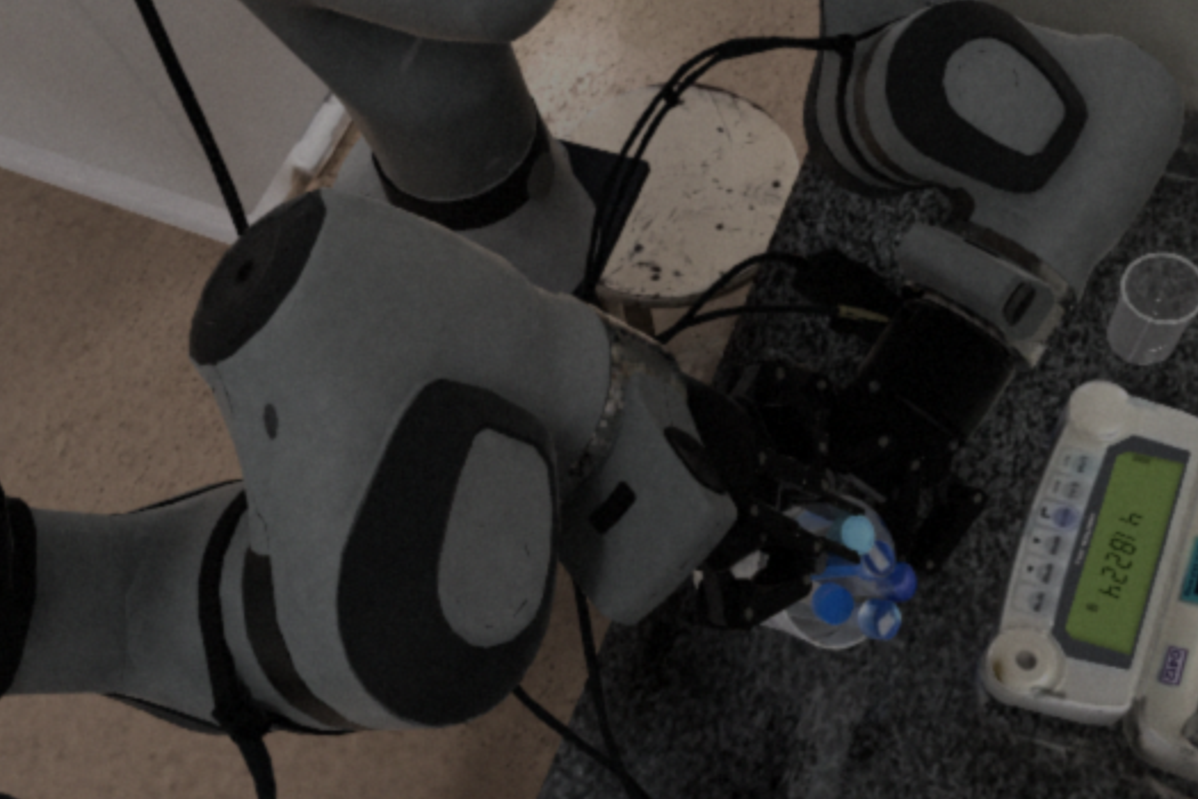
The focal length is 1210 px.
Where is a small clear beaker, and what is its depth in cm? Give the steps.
Position in the image: (1137, 334)
Edge pixels: (1119, 355), (1184, 258)
Size in pixels = √((1184 - 1119)² + (355 - 258)²) = 117 px
Actual size ≈ 7.9 cm
Distance = focal length × actual size / size in pixels = 1210 × 7.9 / 117 = 81.7 cm
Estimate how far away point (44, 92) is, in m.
1.989
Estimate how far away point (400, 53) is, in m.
0.699
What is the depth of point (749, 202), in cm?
137.5
